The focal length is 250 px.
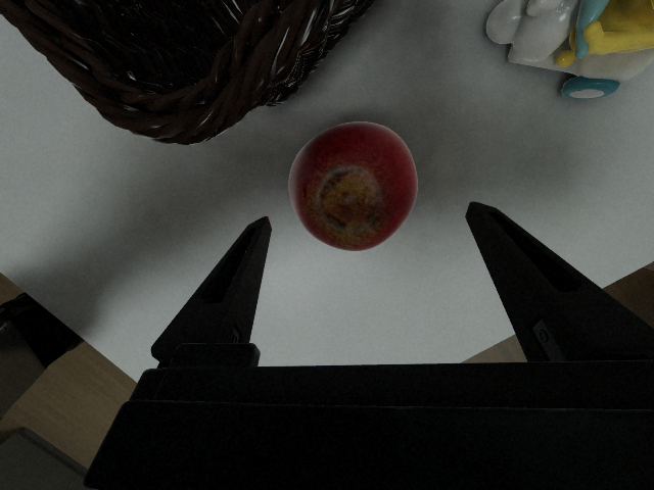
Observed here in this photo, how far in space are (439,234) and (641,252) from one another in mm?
156

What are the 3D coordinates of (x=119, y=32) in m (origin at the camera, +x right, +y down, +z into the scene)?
(-0.083, -0.085, 0.099)

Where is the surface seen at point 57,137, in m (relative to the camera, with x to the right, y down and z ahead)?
(-0.209, -0.083, 0.193)

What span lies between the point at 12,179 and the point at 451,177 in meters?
0.352

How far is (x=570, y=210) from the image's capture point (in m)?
0.188

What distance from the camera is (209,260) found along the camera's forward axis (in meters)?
0.218

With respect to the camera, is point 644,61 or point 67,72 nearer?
point 67,72

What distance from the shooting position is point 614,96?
0.164m

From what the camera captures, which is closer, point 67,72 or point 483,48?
point 67,72

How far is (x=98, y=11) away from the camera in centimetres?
9.2

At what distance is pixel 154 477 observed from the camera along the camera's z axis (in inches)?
1.56

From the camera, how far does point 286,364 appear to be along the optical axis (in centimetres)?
24.9

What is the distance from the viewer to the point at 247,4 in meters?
0.151

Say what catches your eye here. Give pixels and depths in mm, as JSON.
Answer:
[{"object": "red fruit", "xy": [374, 170], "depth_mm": 120}]

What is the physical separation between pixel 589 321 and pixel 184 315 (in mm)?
108

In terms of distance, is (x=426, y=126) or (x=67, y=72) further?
(x=426, y=126)

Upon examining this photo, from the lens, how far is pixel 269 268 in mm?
217

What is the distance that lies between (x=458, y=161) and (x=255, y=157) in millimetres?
150
